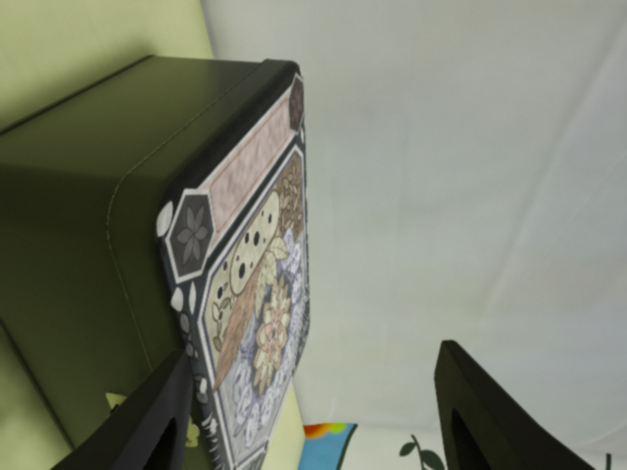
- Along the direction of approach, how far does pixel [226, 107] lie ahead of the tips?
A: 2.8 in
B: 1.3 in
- A
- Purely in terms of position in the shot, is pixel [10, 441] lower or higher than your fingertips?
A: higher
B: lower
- B
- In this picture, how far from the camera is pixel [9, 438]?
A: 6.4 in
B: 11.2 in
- A
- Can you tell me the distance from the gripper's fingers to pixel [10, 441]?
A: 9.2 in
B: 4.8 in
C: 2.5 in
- B
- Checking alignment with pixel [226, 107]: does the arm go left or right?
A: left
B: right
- A
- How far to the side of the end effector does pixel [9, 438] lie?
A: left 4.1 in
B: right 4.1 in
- A
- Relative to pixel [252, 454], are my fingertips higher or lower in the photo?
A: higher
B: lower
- A
